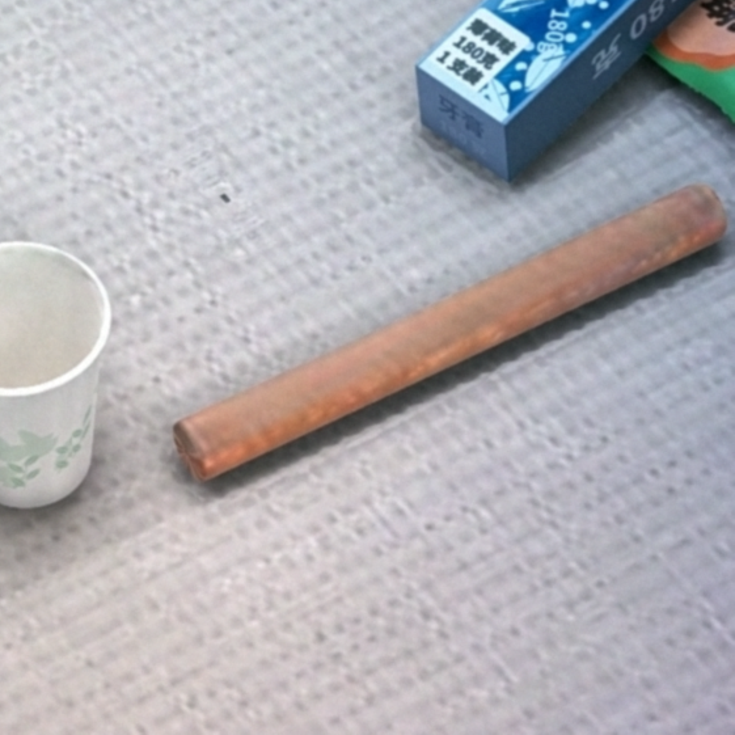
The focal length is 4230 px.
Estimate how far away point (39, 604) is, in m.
1.606
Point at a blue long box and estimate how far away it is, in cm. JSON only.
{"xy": [554, 39], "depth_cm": 170.4}
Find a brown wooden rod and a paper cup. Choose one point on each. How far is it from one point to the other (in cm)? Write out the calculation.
Brown wooden rod: pixel (202, 442), depth ≈ 161.8 cm
Paper cup: pixel (28, 329), depth ≈ 163.1 cm
Gap across the image ≈ 8.0 cm
Depth gap = 163.1 - 161.8 = 1.3 cm
Straight-line distance = √(gap across the image² + depth gap²) = √(8.0² + 1.3²) = 8.1 cm
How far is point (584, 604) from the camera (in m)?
1.594
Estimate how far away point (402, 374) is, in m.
1.642
